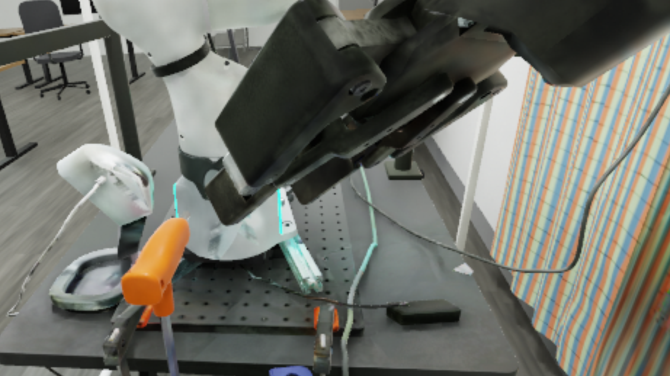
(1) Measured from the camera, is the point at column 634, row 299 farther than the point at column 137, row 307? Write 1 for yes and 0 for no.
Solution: 1
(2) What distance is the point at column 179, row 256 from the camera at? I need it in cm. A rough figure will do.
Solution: 23
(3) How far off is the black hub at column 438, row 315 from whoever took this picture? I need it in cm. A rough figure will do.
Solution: 56
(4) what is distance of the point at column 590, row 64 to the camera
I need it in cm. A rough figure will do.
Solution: 14
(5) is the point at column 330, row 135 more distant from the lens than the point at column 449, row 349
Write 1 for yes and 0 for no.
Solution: 0
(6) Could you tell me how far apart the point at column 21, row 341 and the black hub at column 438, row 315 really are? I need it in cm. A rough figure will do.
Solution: 50
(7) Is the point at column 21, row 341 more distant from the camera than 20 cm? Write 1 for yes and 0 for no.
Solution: 1
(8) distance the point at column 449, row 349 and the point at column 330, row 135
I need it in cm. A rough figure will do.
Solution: 43
